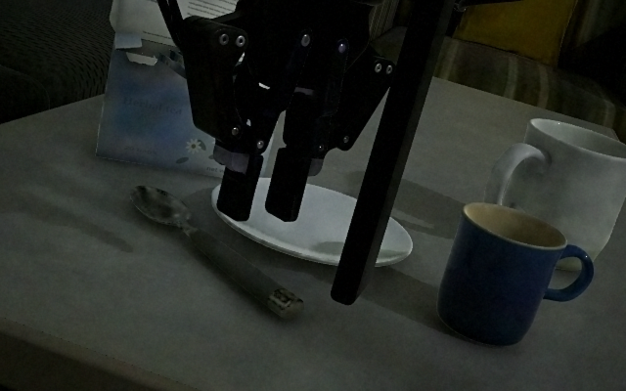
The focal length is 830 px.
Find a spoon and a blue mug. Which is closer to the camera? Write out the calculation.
Spoon: pixel (143, 200), depth: about 54.4 cm
Blue mug: pixel (473, 303), depth: about 46.8 cm
Comparison: 46.8 < 54.4
Closer: blue mug
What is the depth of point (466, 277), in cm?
46.9
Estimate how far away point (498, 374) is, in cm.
44.9
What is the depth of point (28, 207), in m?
0.499
